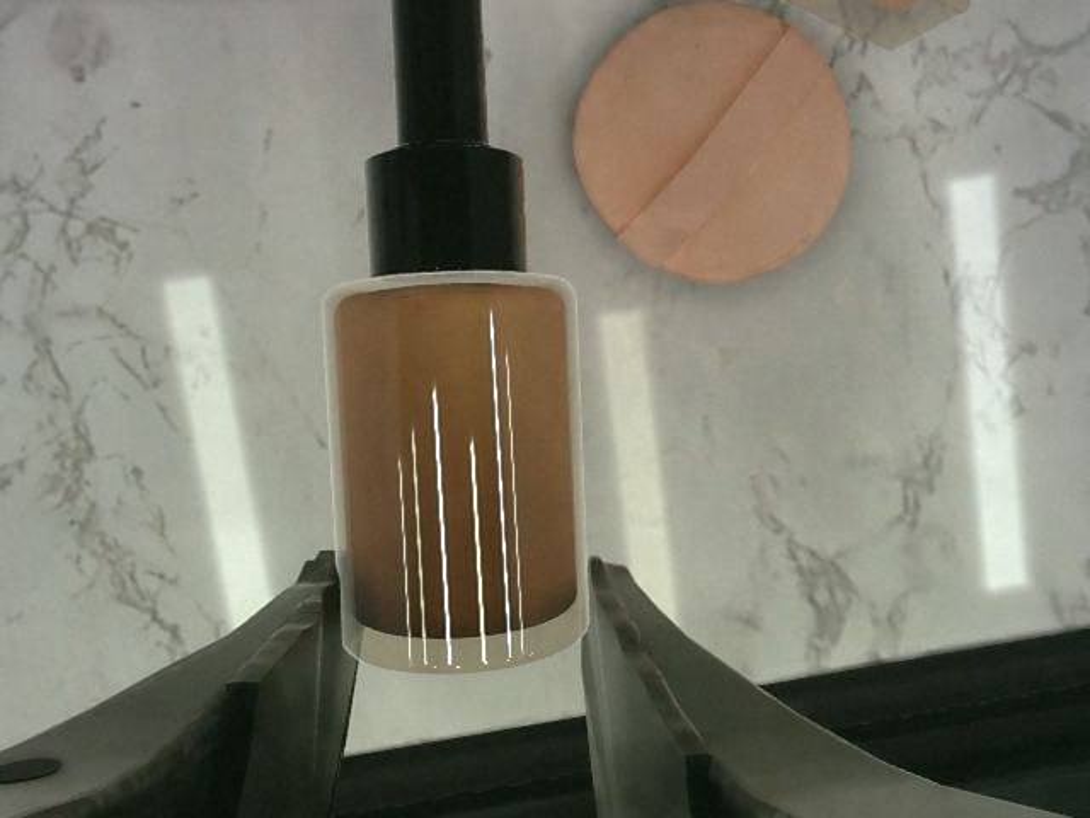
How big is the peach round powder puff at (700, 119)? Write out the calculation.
Actual size ≈ 6.2 cm
Edges: (638, 25), (793, 258)
Size in pixels = √((793 − 638)² + (258 − 25)²) = 280 px
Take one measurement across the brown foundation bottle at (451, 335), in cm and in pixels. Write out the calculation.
Actual size ≈ 3.5 cm
Edges: (323, 341), (577, 331)
Size in pixels = √((577 − 323)² + (341 − 331)²) = 254 px
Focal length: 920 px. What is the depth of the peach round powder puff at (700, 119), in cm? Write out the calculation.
Distance from the camera = focal length × actual size ÷ size in pixels = 920 × 6.2 ÷ 280 = 20.4 cm
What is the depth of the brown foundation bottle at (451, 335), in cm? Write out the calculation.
Distance from the camera = focal length × actual size ÷ size in pixels = 920 × 3.5 ÷ 254 = 12.7 cm
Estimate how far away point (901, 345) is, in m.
0.22
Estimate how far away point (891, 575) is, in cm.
22.9
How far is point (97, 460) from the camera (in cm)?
20.5
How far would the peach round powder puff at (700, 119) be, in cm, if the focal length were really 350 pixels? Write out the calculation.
Distance from the camera = focal length × actual size ÷ size in pixels = 350 × 6.2 ÷ 280 = 7.8 cm
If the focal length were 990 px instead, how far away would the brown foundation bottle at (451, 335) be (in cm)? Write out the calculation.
Distance from the camera = focal length × actual size ÷ size in pixels = 990 × 3.5 ÷ 254 = 13.6 cm
